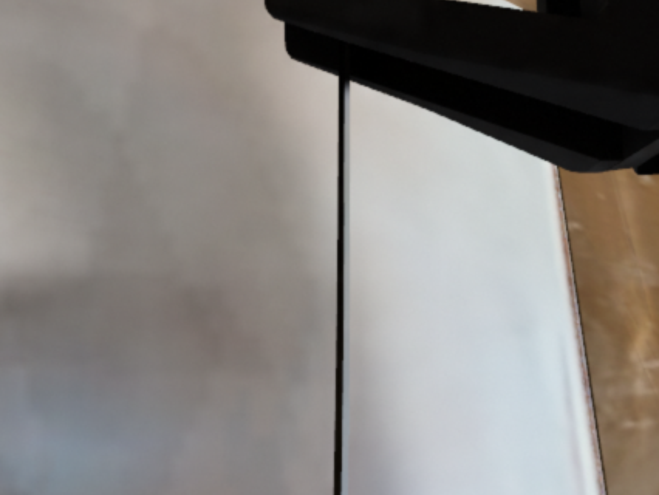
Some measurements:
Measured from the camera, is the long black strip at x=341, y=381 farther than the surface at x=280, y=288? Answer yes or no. no
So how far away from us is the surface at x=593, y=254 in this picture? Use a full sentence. From where the picture was taken, the surface at x=593, y=254 is about 419 mm away.
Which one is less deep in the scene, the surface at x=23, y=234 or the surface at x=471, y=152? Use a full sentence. Between the surface at x=471, y=152 and the surface at x=23, y=234, the nearer to the camera turns out to be the surface at x=23, y=234.
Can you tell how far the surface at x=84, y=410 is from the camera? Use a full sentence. The camera is separated from the surface at x=84, y=410 by 215 mm.
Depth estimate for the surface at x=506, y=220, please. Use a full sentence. The distance between the lens and the surface at x=506, y=220 is 348 mm.
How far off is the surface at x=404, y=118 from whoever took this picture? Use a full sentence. The camera sees the surface at x=404, y=118 at a depth of 333 mm.
